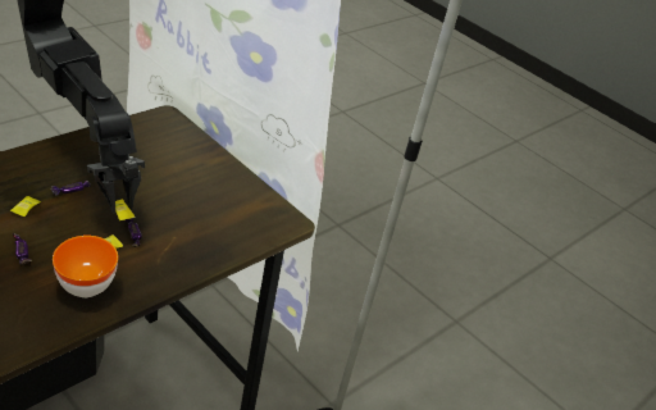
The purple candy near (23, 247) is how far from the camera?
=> 1.55 m
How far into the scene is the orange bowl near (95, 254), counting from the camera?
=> 1.52 m
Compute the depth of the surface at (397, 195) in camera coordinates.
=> 1.71 m
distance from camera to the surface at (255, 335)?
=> 1.98 m
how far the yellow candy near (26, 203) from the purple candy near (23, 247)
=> 0.14 m
